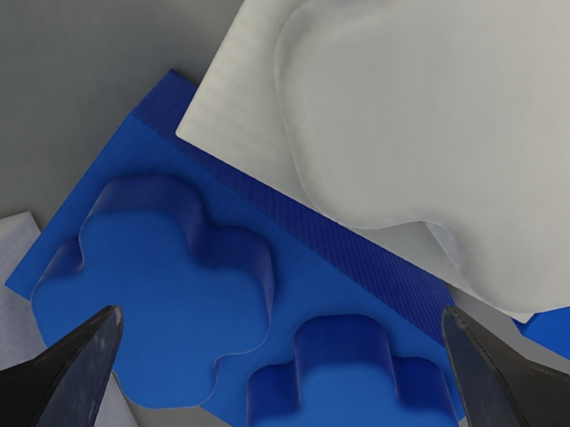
Question: the spot at (545,377) further from lens than the spot at (342,53)
(a) Yes
(b) No
Answer: b

Question: Can you tell how far the spot at (164,284) is from the camera?
(a) 330mm
(b) 3136mm
(c) 1481mm
(d) 699mm
Answer: a

Question: When you look at this picture and think about how far things are from the camera, which would you say is nearer, the spot at (463,149) or the spot at (29,98)?
(a) the spot at (29,98)
(b) the spot at (463,149)
Answer: b

